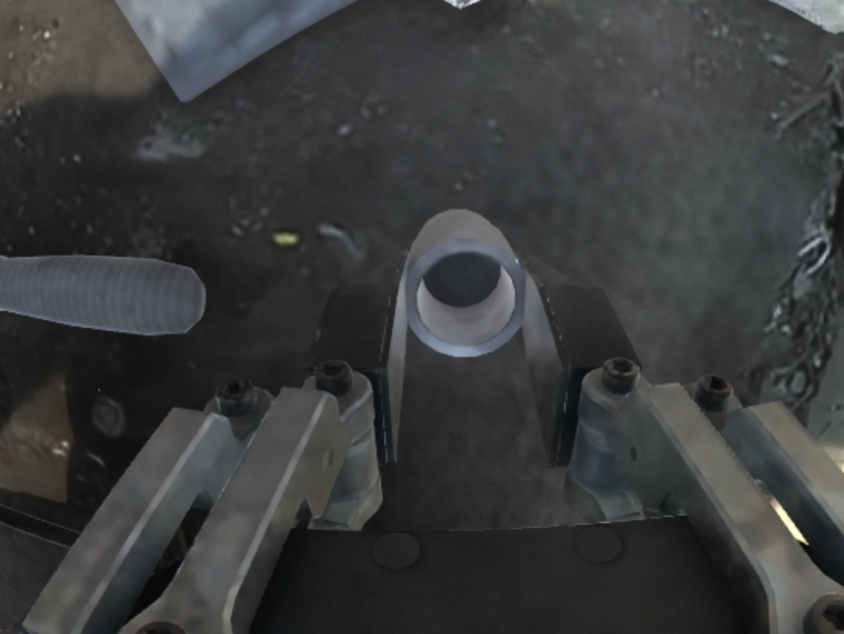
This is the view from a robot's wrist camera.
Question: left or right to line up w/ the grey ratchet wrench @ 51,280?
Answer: left

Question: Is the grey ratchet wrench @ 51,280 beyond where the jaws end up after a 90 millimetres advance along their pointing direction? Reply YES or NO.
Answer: NO

